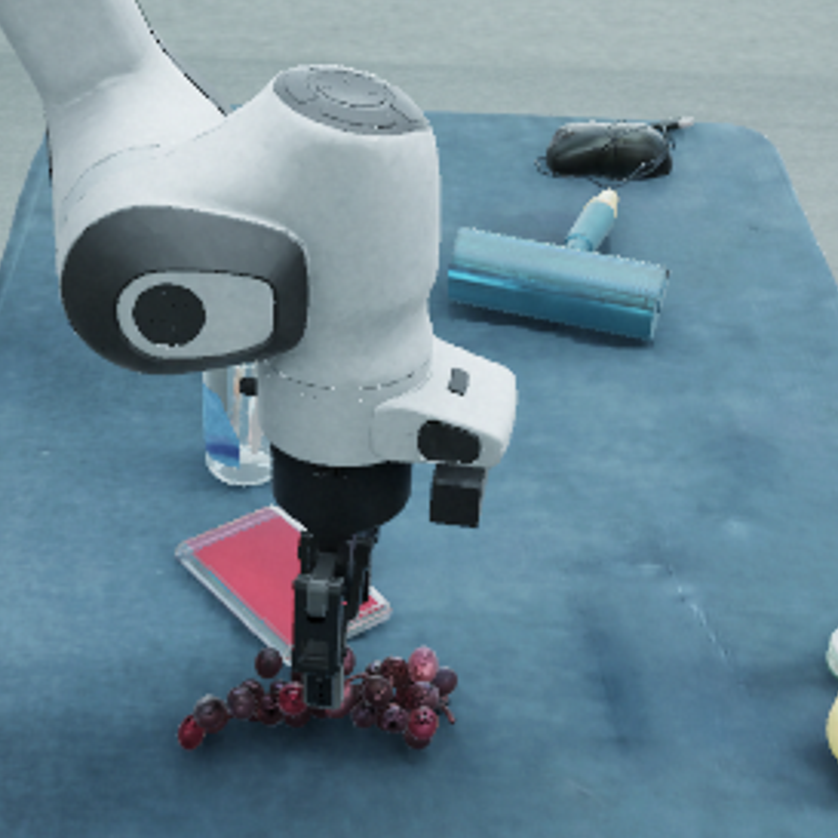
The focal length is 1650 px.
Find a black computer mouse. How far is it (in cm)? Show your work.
Location: (566, 155)
Endpoints: (537, 157), (668, 150)
Span in the image = √((668 - 537)² + (157 - 150)²) = 131 px
Actual span ≈ 12.4 cm
Depth = focal length · actual span / span in the image = 1650 · 12.4 / 131 = 156.2 cm
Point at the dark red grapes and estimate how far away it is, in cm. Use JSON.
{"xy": [422, 676], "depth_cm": 97.9}
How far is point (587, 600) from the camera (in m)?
1.097
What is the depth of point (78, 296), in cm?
73.5
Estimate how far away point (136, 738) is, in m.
0.979
